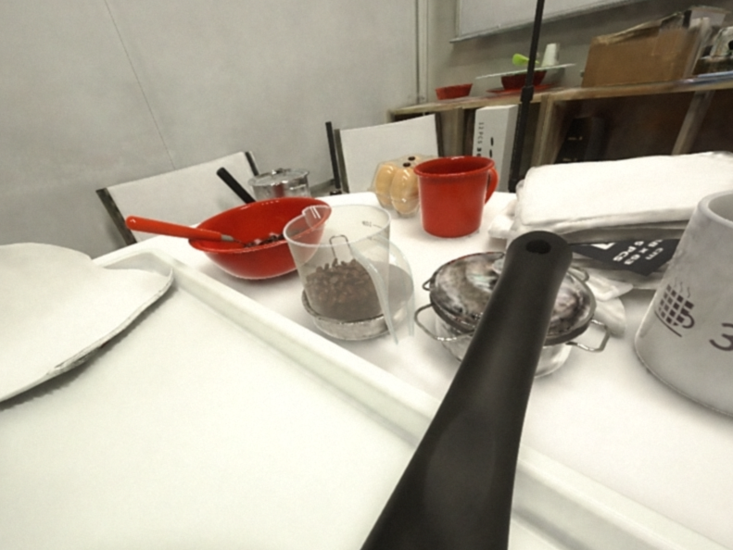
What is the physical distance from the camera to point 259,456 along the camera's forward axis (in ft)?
0.55

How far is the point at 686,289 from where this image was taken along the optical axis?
17.2cm

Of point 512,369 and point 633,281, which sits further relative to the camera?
point 633,281

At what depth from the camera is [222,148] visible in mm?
1025

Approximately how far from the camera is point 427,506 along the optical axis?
3.40 inches

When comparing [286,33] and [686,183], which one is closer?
[686,183]

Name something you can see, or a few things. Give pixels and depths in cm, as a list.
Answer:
- red mug (453, 216): 36.9 cm
- frying pan (431, 531): 8.3 cm
- clear container (350, 263): 21.1 cm

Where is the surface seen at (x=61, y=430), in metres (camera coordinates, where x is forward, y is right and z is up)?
(0.193, -0.207, -0.105)

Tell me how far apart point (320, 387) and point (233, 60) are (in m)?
1.15

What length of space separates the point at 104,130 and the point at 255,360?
960 mm

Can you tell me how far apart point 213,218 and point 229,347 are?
0.20 m

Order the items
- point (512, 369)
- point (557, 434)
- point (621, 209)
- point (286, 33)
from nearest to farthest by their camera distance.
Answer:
point (512, 369)
point (557, 434)
point (621, 209)
point (286, 33)

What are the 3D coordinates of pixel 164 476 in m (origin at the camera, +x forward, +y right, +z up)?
(0.163, -0.114, -0.113)

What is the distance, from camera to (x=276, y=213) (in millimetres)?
422

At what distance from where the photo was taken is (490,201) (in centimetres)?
48.7

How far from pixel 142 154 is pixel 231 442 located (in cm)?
101.4

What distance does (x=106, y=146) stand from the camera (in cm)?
81.2

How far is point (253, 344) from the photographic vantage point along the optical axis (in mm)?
249
